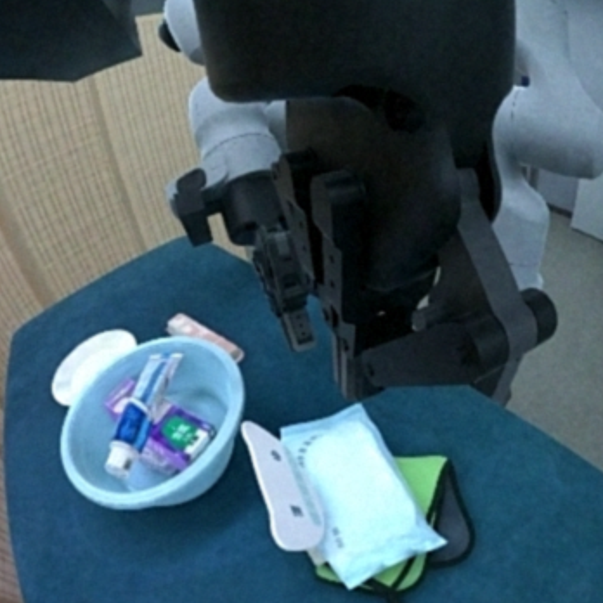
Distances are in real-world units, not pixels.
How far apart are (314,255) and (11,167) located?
4.522 ft

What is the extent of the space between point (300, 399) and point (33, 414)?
20.98 inches

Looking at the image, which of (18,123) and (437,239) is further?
(18,123)

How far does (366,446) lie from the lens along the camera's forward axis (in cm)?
30.0

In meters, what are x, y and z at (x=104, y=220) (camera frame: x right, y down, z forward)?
(-0.825, -0.362, 1.194)

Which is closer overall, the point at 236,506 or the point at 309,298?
the point at 236,506

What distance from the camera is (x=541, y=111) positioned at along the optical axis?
0.882ft

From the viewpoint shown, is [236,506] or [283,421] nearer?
[236,506]

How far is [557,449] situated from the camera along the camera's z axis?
299 millimetres

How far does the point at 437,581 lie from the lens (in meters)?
0.215

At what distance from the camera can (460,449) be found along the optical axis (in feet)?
1.103

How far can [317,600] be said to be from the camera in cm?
22.0

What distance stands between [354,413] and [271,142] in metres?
0.310

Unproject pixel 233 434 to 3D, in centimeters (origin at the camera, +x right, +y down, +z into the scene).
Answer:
(-7.0, 13.3, 30.7)

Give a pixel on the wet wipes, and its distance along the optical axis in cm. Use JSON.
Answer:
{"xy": [338, 512], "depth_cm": 24.5}

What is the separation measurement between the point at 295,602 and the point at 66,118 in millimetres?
1530

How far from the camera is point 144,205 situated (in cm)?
131.0

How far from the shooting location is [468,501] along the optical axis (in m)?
0.280
